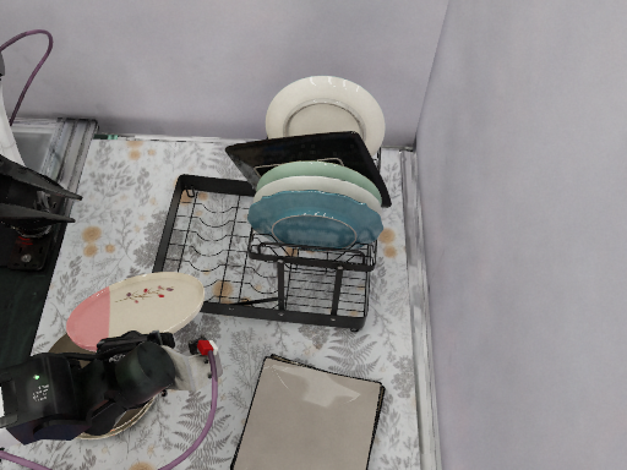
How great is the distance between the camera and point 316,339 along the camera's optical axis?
1209 mm

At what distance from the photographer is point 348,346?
120.2 cm

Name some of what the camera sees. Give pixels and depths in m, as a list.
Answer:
- blue plate [303, 225]: 0.969 m
- black dish rack [222, 309]: 1.182 m

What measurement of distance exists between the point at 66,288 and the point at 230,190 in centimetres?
37.7

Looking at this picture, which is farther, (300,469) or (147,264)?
(147,264)

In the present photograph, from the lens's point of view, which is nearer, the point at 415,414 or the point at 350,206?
the point at 350,206

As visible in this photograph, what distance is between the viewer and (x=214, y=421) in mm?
1118

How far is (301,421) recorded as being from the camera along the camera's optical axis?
1.103 m

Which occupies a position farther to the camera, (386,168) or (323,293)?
(386,168)

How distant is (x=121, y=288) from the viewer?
41.62 inches

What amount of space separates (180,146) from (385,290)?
573 millimetres

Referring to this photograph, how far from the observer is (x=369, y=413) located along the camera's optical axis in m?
1.106

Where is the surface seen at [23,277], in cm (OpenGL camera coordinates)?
(-56.9, -8.3, -126.3)

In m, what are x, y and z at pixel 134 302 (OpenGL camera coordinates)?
(-0.282, -0.107, -1.009)

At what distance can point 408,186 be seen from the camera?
1.439 metres

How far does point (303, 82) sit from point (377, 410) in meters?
0.567

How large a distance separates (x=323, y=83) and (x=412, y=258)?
46.2 cm

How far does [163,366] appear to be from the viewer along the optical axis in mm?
723
